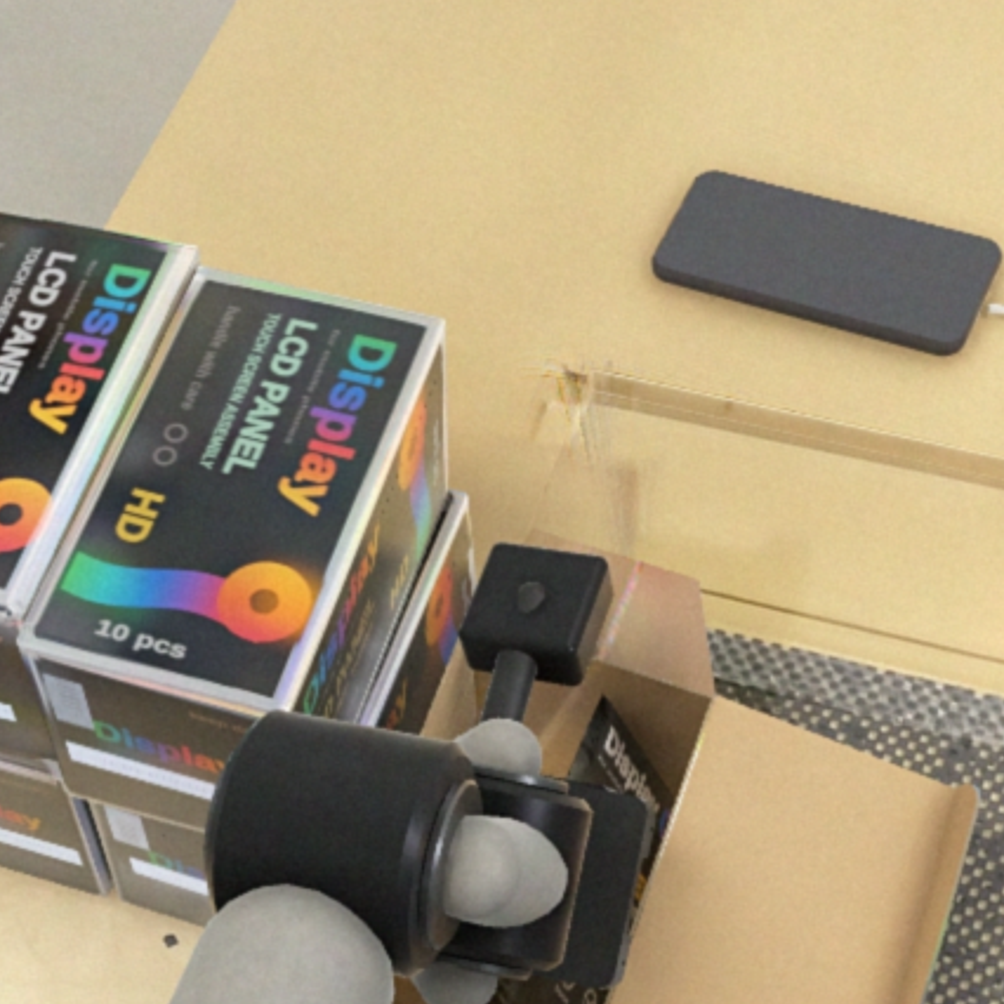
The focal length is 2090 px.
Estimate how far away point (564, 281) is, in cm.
105.1
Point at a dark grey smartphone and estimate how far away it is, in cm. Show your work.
Position in the image: (712, 234)
Opposite edges: (672, 219), (984, 303)
Size in the image = √((984 − 672)² + (303 − 219)²) = 323 px
Physical size ≈ 15.7 cm
Distance from the camera = focal length × physical size / size in the image = 2090 × 15.7 / 323 = 101.6 cm
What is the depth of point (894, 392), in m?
0.991
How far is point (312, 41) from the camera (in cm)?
116.5
